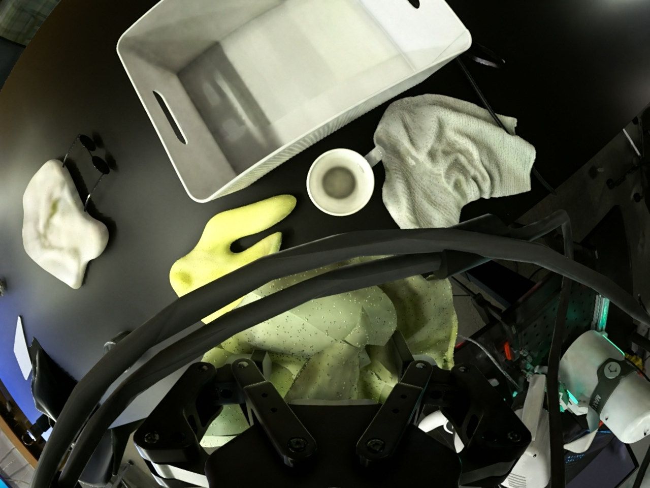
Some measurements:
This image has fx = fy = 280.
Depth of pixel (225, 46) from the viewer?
Depth: 39.2 cm.
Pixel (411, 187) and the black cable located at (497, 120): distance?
Somewhere around 20.5 cm.
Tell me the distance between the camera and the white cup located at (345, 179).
Estimated at 43.7 cm.
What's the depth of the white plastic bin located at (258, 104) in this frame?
Looks like 41.6 cm.
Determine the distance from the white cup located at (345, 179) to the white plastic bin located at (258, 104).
Estimated: 19.1 cm.
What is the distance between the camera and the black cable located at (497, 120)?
Roughly 39.1 cm from the viewpoint.
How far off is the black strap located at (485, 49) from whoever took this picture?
Around 37.7 cm.
